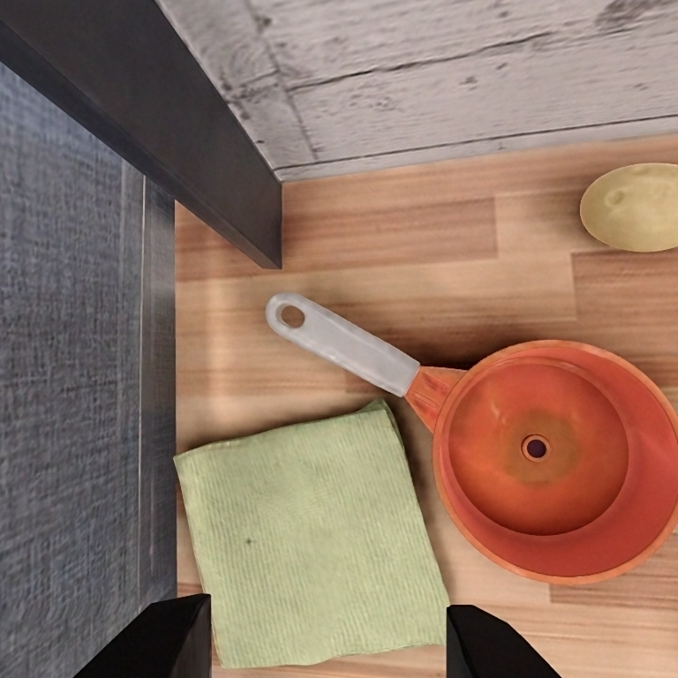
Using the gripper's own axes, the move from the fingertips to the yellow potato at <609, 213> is 0.105m right, 0.119m up and 0.058m forward.
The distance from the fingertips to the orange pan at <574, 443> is 0.129m.
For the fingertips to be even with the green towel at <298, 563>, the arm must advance 0.081m.
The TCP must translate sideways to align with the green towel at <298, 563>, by 0.015m left.
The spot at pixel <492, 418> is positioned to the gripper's right.
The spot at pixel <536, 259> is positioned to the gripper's right.
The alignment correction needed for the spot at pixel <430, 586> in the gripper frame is 0.040m right and 0.031m down.
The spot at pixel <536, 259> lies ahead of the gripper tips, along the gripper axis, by 0.085m.
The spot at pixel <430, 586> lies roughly 0.089m from the fingertips.
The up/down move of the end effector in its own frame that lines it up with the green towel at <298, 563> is 0.026m down.
